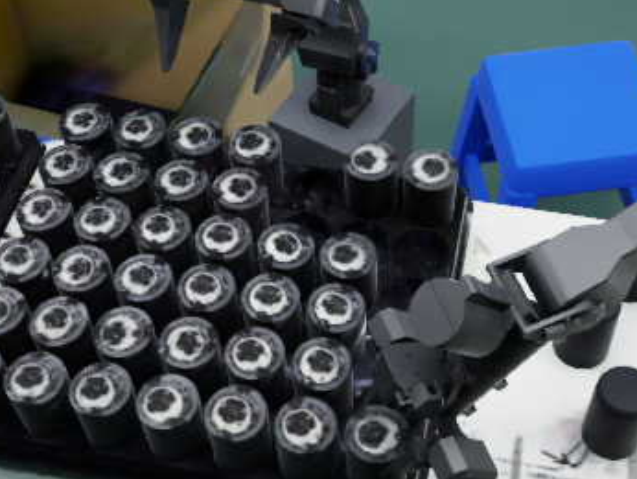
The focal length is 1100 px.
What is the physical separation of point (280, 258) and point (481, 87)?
86.4 cm

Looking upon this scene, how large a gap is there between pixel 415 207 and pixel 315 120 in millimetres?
237

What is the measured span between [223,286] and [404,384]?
290 mm

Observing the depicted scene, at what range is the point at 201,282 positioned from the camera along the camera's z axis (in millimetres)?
1150

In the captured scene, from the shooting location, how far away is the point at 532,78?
6.118ft

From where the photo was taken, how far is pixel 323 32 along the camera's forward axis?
1.289 m

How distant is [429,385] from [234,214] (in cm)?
37.2

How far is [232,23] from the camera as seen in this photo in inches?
71.81

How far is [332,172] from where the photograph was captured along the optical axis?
1.322 metres

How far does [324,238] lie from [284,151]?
20.3cm

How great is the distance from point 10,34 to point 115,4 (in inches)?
10.72

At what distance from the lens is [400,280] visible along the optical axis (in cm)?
122.6

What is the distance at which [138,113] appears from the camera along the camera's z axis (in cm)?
130.1

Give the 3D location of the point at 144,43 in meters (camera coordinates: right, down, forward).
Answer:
(-0.357, -0.403, 2.268)

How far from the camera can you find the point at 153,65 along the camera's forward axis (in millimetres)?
2312

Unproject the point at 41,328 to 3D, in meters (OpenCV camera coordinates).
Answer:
(-0.283, 0.091, 1.123)

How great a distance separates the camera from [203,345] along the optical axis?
110.3 centimetres

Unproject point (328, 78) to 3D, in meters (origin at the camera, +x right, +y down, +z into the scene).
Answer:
(0.013, -0.199, 1.358)
